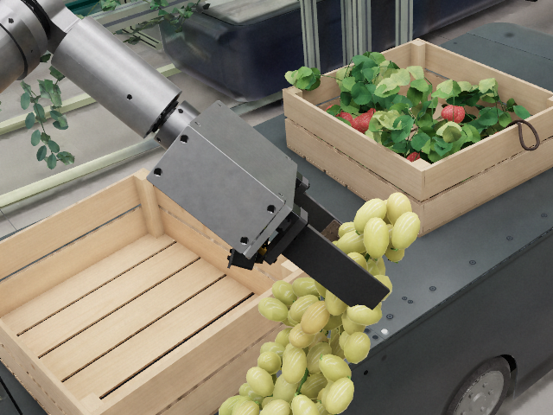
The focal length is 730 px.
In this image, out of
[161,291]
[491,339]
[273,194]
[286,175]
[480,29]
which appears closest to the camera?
[273,194]

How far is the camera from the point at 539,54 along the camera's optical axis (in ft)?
6.29

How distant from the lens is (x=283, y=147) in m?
1.64

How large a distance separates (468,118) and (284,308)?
111.4cm

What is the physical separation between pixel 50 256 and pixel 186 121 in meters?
0.85

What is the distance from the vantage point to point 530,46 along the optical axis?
77.46 inches

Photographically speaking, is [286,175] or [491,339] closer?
[286,175]

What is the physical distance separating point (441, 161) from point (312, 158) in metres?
0.35

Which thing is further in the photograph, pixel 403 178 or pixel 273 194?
pixel 403 178

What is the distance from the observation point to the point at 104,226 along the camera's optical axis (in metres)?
1.33

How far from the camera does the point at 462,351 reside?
1.31m

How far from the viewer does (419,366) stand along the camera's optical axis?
123.4 cm

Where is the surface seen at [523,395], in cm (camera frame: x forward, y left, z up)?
(160.4, -54.4, -41.4)

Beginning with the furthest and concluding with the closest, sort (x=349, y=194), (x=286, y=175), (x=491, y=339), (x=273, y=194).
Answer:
(x=349, y=194)
(x=491, y=339)
(x=286, y=175)
(x=273, y=194)

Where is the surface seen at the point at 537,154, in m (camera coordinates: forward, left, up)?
(1.431, -0.514, 0.104)

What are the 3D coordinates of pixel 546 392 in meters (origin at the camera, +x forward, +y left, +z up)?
(1.606, -0.596, -0.407)

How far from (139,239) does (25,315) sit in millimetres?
254

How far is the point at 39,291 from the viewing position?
4.200 ft

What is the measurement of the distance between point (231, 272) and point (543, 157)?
0.67 m

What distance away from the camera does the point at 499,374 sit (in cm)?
144.8

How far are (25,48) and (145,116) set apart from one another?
3.41 inches

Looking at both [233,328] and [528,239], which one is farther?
[528,239]

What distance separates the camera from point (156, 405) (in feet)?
3.12
